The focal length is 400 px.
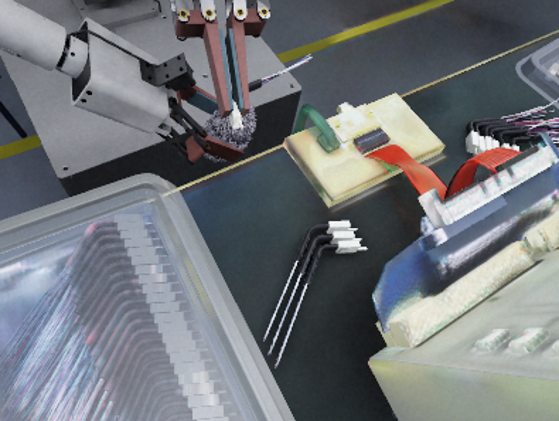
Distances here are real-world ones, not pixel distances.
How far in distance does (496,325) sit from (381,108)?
296 millimetres

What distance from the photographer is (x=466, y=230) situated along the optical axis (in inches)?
8.78

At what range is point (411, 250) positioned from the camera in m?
0.209

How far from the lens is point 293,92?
36.39 inches

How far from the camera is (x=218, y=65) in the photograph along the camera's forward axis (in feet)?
0.982

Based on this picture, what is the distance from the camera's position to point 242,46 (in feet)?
1.001

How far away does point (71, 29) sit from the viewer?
3.042ft

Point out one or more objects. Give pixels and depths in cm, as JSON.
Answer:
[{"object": "black wire harness", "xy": [337, 236], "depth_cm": 33.2}, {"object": "yellow board", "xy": [341, 176], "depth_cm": 36.5}]

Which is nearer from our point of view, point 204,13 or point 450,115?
point 204,13

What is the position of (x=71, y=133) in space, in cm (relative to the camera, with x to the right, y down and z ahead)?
(-41.4, -14.9, 78.1)

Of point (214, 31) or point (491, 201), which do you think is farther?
point (214, 31)

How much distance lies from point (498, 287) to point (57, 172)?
2.479ft

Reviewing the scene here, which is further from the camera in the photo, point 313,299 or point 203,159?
point 203,159

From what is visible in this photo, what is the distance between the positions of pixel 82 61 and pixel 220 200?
17.8 centimetres

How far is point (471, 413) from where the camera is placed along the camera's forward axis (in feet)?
0.454

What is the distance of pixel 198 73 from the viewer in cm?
91.4

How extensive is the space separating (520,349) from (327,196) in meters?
0.234

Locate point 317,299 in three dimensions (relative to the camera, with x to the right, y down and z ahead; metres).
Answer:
(0.030, 0.072, 0.313)
